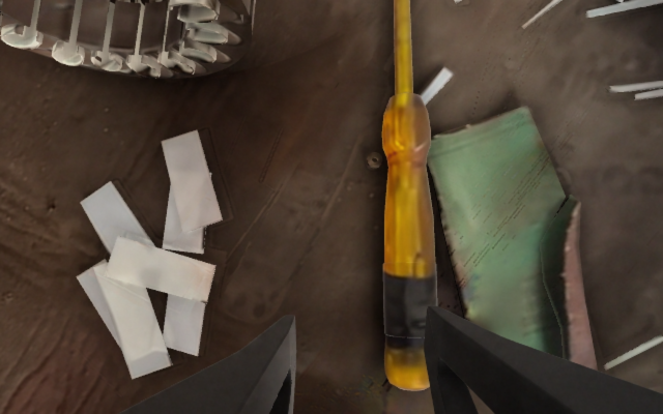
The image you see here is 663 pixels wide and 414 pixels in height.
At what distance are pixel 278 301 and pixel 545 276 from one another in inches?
3.74

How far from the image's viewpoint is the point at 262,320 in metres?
0.161

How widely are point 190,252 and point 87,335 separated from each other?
0.048m

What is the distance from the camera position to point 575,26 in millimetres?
174

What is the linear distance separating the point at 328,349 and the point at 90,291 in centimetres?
8.8

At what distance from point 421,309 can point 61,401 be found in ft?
0.428

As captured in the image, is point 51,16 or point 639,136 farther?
point 639,136

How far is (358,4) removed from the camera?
7.00 inches

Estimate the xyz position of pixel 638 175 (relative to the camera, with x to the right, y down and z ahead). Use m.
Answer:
(0.113, -0.012, 0.164)

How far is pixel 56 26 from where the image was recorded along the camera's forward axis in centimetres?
14.7

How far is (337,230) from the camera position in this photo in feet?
0.542

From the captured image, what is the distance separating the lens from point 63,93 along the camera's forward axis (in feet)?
0.579

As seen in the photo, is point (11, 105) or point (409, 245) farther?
point (11, 105)

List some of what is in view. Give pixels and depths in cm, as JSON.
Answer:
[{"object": "yellow screwdriver", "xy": [402, 267], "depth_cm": 14.5}]

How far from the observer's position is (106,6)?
0.512ft

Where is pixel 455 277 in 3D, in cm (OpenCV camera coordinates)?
(4.4, 2.5, 15.8)

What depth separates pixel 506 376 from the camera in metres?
0.069
